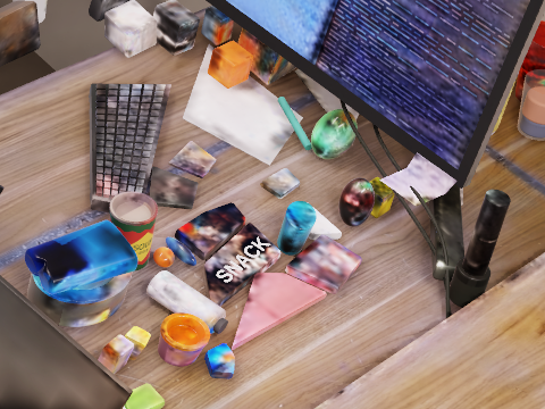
So is the point at [350, 344] further from the camera than 1.1 metres, would you say?
Yes.
Camera-wise, the white bottle located at [215, 315] or the clear cup located at [536, 115], which is closer? Tell me briefly.
That would be the white bottle.
What's the camera depth reading for the snack packet located at [254, 244] in metres? Tell me briefly.
2.48 metres.
Quick sanity check: the point at [51, 261] more than 1.6 metres out from the camera?
Yes.
What is the depth value of the point at [394, 360] in metres? Tell me briefly.
About 2.23 metres from the camera.
